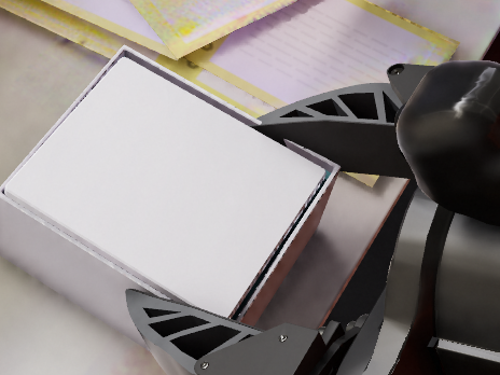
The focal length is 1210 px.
Input: From this photo, how wide is the white rectangle?
Output: 9.1 cm
Input: Depth reading at the white rectangle?
Output: 44.3 cm
